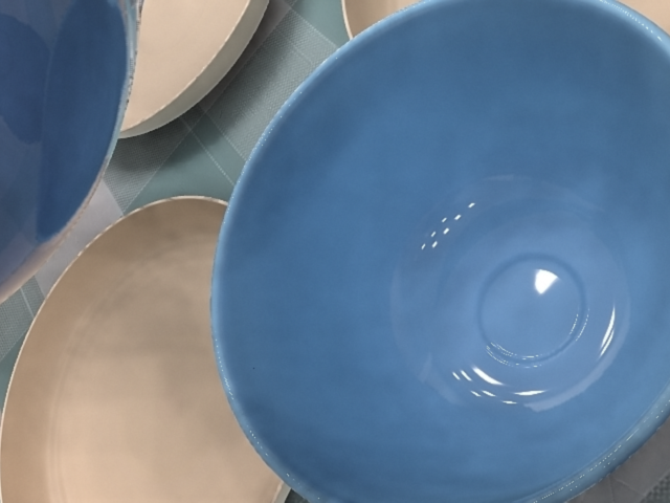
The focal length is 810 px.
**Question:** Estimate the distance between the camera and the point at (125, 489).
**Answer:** Approximately 39 centimetres.

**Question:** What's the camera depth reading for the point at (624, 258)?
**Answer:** Around 29 centimetres.

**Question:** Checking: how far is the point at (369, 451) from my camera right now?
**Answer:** 27 centimetres, roughly.

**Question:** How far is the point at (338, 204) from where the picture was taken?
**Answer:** Roughly 32 centimetres from the viewpoint.

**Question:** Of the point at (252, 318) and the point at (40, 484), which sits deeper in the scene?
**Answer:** The point at (40, 484) is the farther one.

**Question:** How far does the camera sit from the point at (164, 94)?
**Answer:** Maybe 48 centimetres.

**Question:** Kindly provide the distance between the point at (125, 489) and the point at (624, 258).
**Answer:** 26 centimetres or so.

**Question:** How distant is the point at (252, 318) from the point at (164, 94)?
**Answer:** Roughly 24 centimetres in a straight line.

